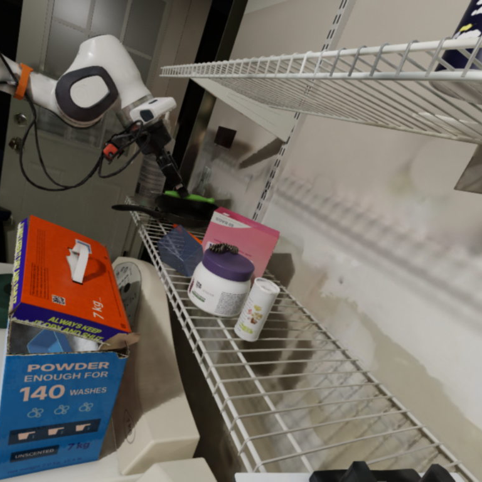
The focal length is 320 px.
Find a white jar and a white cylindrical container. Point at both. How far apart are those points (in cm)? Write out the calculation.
White jar: pixel (218, 302), depth ≈ 51.1 cm
White cylindrical container: pixel (245, 328), depth ≈ 48.5 cm
Gap in the image plane ≈ 5.2 cm
Depth gap = 51.1 - 48.5 = 2.6 cm
Total distance = √(gap in the image plane² + depth gap²) = √(5.2² + 2.6²) = 5.8 cm
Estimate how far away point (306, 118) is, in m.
0.82
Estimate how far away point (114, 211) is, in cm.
214.3
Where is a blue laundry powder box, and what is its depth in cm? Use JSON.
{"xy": [81, 383], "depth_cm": 47.0}
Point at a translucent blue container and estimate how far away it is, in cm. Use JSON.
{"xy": [176, 250], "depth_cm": 58.8}
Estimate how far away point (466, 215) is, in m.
0.47
